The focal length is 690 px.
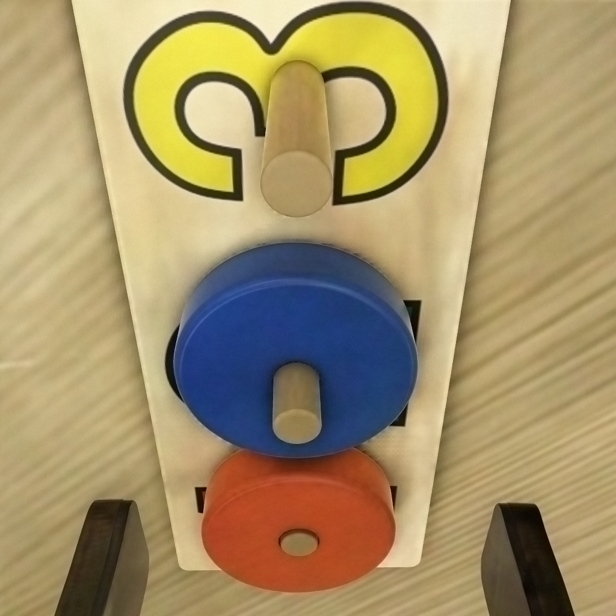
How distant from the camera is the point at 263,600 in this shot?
0.182 metres

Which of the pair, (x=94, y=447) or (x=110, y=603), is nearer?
(x=110, y=603)

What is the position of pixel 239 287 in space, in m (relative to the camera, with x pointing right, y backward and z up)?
(-0.009, -0.095, 0.003)

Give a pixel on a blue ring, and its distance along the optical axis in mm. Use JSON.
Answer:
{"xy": [242, 328], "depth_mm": 99}

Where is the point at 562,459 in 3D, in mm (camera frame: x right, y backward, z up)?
(56, -151, -33)

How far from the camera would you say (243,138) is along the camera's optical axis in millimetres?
93

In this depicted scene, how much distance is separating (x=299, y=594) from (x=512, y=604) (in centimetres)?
8.3

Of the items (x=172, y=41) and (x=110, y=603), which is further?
(x=110, y=603)

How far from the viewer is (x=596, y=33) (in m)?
0.098

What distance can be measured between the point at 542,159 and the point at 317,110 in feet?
0.165

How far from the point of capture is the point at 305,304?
97mm

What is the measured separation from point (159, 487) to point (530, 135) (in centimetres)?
10.7

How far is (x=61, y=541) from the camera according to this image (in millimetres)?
166

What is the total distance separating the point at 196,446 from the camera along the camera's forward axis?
12.9 cm

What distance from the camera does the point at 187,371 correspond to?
104 millimetres

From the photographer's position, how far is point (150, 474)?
15.2 cm

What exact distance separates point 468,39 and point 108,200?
0.061 m

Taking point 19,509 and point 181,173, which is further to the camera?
point 19,509
